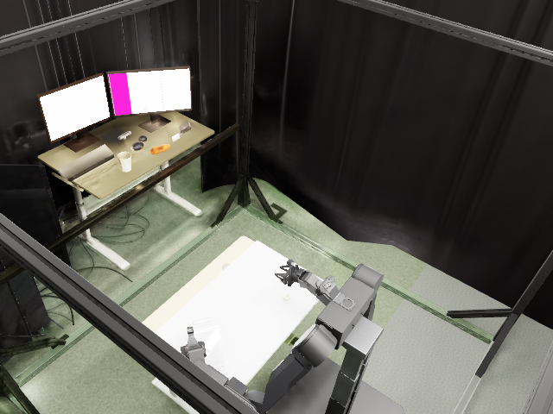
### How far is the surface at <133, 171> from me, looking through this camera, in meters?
Approximately 3.05 meters.

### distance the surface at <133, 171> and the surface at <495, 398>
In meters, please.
Approximately 2.60 meters.

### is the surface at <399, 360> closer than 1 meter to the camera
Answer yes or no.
No.

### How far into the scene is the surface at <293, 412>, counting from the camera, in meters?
Approximately 2.48 meters.

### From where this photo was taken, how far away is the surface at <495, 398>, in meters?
Approximately 2.89 meters.

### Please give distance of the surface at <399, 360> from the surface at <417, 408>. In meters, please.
Approximately 0.31 meters.

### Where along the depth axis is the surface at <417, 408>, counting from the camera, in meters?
Approximately 2.81 meters.

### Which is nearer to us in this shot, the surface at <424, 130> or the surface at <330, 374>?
The surface at <330, 374>.

